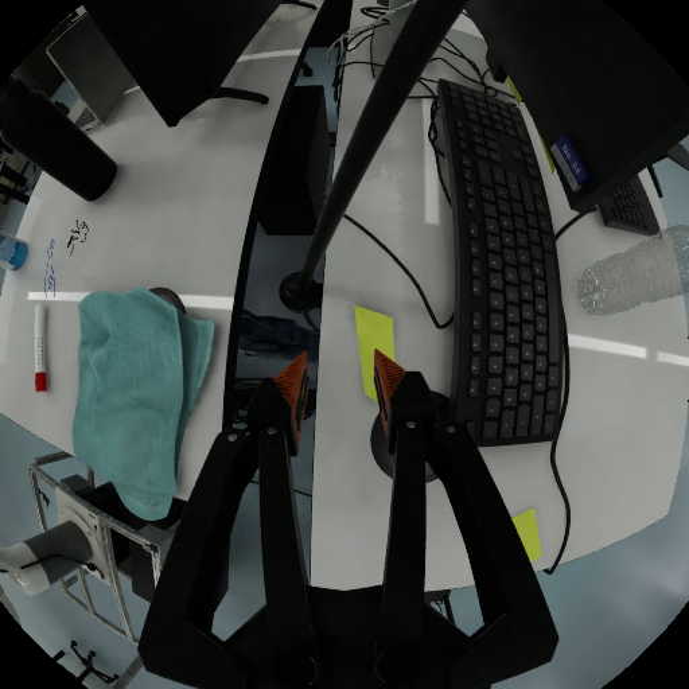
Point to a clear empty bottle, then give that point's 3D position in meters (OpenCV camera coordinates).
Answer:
[661,263], at (0.260, -0.067, 0.135)

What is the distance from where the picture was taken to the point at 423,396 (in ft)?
0.460

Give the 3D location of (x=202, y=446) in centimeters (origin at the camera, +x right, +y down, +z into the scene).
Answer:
(-14.5, 10.4, 26.6)

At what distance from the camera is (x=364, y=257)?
0.904 ft

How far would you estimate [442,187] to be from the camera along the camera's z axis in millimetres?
281

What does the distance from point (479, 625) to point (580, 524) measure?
1.417 meters

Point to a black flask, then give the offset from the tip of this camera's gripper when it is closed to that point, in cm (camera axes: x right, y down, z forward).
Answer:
[74, 166], offset (-36.0, -25.6, 2.4)

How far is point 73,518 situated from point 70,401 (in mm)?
514

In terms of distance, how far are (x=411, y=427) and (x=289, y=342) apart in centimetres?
39.7

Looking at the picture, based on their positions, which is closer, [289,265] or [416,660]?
[416,660]

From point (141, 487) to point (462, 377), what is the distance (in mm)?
345

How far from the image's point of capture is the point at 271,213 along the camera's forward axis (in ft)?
3.025

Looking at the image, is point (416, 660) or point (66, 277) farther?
point (66, 277)

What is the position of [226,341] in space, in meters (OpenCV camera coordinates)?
(-0.116, -0.003, 0.276)

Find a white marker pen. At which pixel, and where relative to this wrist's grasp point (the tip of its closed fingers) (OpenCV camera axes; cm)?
(39, 316), offset (-45.8, -5.9, 7.5)

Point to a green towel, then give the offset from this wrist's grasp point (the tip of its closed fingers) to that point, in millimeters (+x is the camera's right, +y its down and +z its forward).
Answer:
[156, 396], offset (-183, 34, 48)

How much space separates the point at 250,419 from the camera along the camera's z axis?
13.3cm

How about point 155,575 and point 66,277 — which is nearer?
point 66,277

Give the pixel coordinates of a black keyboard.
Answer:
[501, 218]

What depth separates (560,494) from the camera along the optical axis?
245 millimetres

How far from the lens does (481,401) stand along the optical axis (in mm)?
230

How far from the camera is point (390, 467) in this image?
10.00 inches
